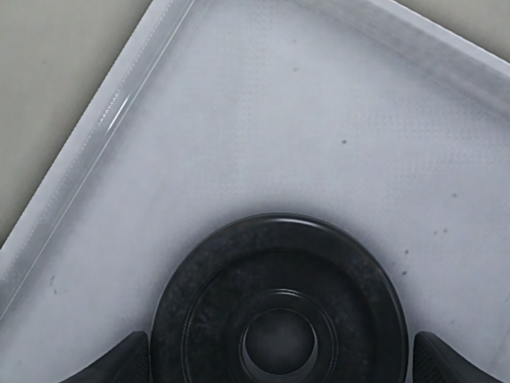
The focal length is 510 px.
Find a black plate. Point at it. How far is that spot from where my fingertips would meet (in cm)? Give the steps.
Where the fingertips would meet: at (280, 362), depth ≈ 18.7 cm
Black plate: at (364, 357), depth ≈ 18.3 cm
Ahead = object depth - fingertip depth = 18.3 - 18.7 = -0.4 cm
Right of the fingertips ≈ 3.0 cm
Down from the fingertips ≈ -0.4 cm
Total distance = √(ahead² + right² + down²) = √((-0.4)² + 3.0² + (-0.4)²) = 3.1 cm
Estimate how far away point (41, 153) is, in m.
0.20
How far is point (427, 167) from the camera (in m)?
0.20
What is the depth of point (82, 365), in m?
0.19
